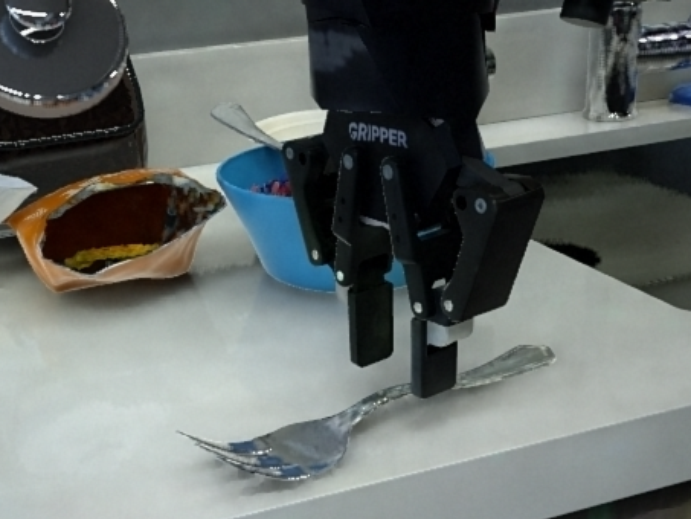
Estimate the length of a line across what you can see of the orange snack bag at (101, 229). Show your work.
Physical span ~ 12.1 cm
Edges: (20, 241), (214, 214)
Span in pixels = sqrt((214 - 20)**2 + (241 - 214)**2) = 196 px
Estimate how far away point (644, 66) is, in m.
1.029
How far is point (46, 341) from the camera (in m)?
0.603
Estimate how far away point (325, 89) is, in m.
0.408
